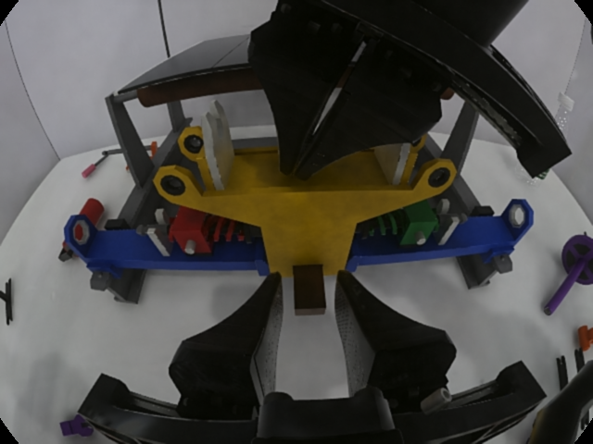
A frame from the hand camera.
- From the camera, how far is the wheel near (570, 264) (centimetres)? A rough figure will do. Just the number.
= 17
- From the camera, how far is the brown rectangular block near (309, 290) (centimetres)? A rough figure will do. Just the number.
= 14
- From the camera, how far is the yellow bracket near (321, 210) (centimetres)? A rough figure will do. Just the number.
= 11
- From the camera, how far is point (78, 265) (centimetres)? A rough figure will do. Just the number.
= 21
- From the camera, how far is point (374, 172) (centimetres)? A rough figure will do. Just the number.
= 12
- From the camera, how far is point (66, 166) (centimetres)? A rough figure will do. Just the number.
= 37
